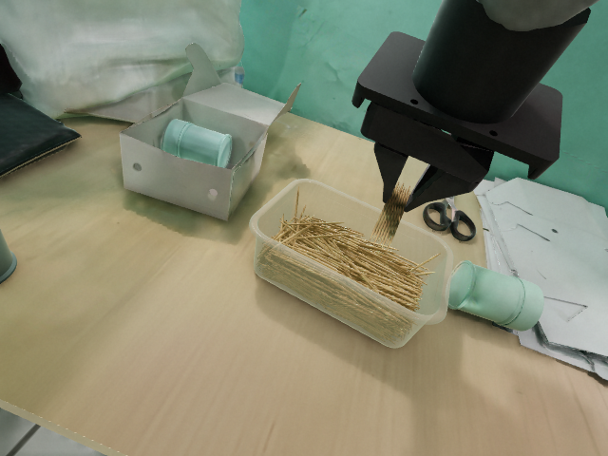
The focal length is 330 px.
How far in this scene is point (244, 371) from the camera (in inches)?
9.14

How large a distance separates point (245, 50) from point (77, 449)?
664 mm

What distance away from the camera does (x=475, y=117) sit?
0.156 meters

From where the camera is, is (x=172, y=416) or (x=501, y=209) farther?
(x=501, y=209)

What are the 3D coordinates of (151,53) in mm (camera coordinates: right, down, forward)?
(-191, -218, 411)

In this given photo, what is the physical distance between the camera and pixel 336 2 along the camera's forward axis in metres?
0.533

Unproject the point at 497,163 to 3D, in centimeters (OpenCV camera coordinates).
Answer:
(34.7, -11.5, 59.0)

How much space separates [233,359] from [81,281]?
0.442 ft

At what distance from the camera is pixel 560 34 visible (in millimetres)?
125

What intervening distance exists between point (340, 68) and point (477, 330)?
478 millimetres

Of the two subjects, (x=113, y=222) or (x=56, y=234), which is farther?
(x=113, y=222)

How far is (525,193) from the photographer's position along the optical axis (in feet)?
1.810

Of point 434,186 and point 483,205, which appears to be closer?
point 434,186

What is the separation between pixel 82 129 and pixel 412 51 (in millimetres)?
418

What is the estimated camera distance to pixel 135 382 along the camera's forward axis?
8.28 inches

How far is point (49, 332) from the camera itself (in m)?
0.222

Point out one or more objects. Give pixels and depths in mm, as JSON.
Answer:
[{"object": "open cardboard box", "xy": [160, 168], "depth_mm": 322}, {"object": "black handled scissors", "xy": [434, 225], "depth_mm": 430}, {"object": "mint green holder", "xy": [500, 293], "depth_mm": 298}, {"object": "flattened white box", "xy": [482, 199], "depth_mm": 538}]

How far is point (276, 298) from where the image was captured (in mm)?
288
